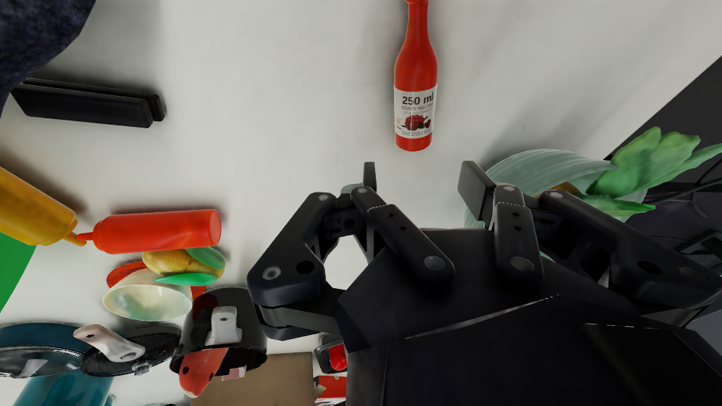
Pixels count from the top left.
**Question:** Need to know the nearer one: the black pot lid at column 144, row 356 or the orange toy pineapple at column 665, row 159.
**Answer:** The orange toy pineapple

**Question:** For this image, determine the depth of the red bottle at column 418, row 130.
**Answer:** 20.3 cm

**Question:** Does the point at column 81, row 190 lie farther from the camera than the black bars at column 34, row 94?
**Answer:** Yes

